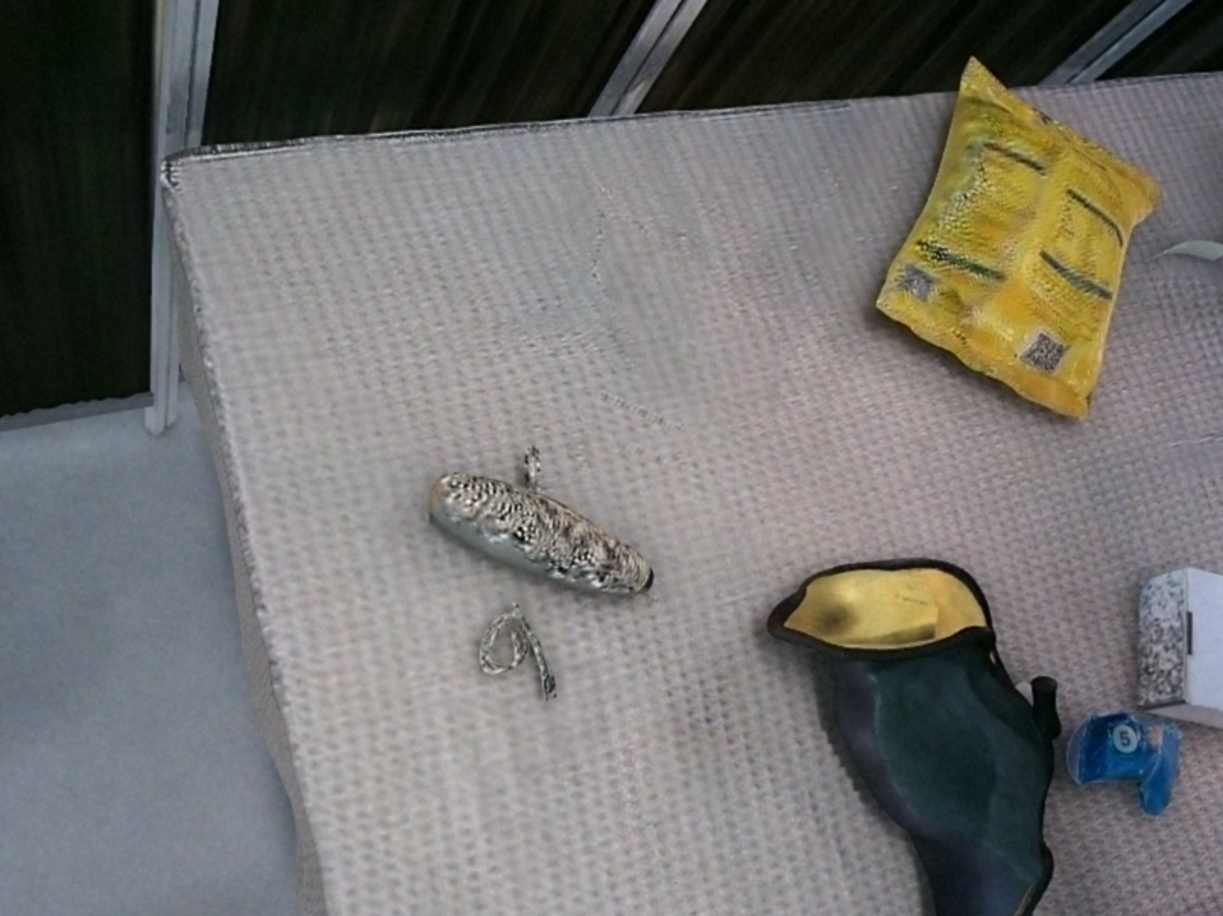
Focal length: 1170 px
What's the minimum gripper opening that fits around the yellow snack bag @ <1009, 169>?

14.2 centimeters or so.

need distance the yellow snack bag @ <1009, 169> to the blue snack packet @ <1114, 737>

I get 38.1 centimeters.

